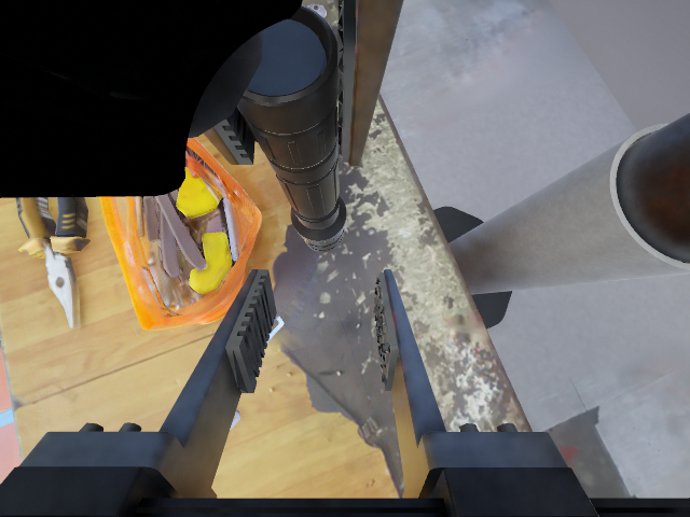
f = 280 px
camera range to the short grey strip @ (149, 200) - 0.275 m
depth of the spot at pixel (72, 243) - 0.269 m
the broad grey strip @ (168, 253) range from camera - 0.266 m
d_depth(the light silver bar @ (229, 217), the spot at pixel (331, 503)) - 0.220 m
